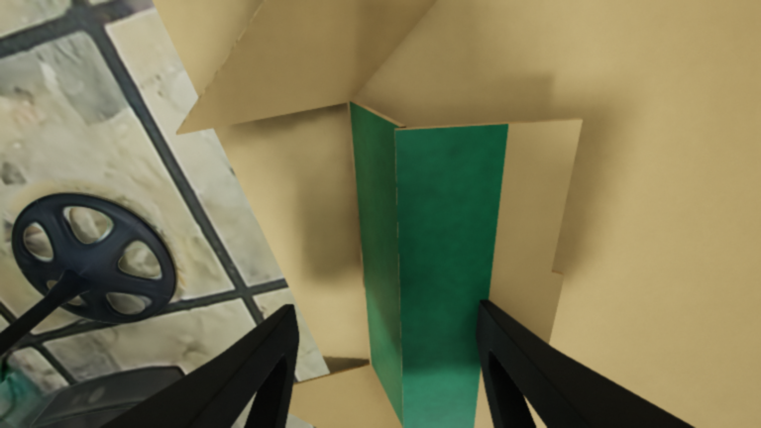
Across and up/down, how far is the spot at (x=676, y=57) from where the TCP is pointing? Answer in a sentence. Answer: To center the spot at (x=676, y=57) on the tool axis, the gripper moves 86 millimetres to the right and 72 millimetres up.
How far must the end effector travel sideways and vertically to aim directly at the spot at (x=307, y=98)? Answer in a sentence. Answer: In the plane at right angles to the fingers, the tool must move to align with the spot at (x=307, y=98) by 24 millimetres to the left and 61 millimetres up.
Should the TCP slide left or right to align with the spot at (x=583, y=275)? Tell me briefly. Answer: Measured against the claw, the spot at (x=583, y=275) lies right.
